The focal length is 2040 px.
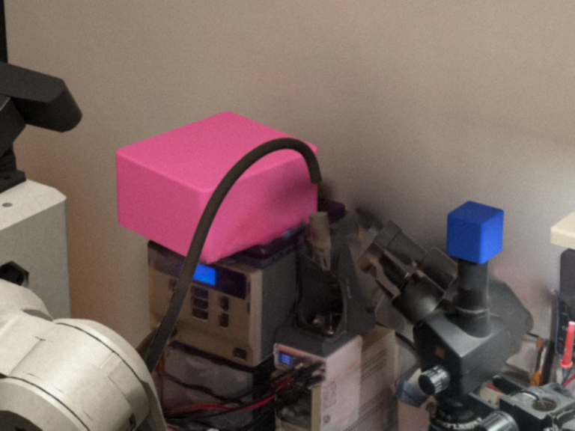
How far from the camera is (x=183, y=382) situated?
2877mm

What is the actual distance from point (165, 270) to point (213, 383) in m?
0.17

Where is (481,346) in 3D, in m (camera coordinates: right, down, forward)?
(0.243, 0.165, 2.567)

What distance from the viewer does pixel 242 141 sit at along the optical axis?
2815mm

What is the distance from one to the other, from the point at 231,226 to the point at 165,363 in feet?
0.88

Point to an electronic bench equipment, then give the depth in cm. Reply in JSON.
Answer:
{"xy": [281, 294], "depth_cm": 279.2}

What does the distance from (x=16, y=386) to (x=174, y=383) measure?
1.14 m

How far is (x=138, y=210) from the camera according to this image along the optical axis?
278.0 cm

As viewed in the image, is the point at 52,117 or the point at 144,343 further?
the point at 144,343

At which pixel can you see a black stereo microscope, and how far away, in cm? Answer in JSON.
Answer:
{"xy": [454, 344], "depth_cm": 255.6}

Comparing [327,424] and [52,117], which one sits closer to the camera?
[52,117]

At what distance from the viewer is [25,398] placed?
68.77 inches

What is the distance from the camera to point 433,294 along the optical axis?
2.57 m

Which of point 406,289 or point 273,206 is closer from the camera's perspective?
point 406,289

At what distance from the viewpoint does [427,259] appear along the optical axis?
8.572 ft

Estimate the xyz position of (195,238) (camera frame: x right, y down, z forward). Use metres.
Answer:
(-0.115, 0.028, 2.535)

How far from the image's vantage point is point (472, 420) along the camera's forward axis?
8.706 ft

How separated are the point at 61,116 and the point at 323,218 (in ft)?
2.88

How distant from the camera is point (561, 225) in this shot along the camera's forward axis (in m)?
2.39
